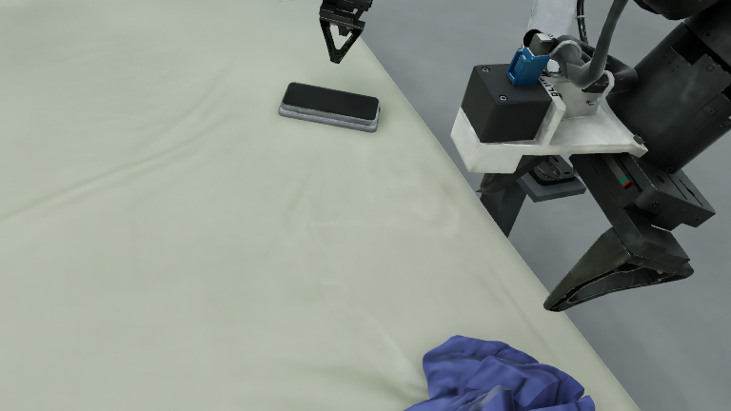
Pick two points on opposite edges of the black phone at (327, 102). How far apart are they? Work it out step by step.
Real size ~ 15.4 cm
Endpoints: (284, 95), (377, 112)
Apparent size = sqrt((377 - 284)**2 + (112 - 95)**2) = 95 px
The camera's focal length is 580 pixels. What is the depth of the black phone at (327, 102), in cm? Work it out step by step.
Depth = focal length * real size / apparent size = 580 * 15.4 / 95 = 94.0 cm
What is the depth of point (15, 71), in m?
0.918
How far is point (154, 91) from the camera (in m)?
0.931
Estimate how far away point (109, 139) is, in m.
0.830
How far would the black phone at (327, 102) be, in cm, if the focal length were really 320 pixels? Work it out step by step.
Depth = focal length * real size / apparent size = 320 * 15.4 / 95 = 51.9 cm
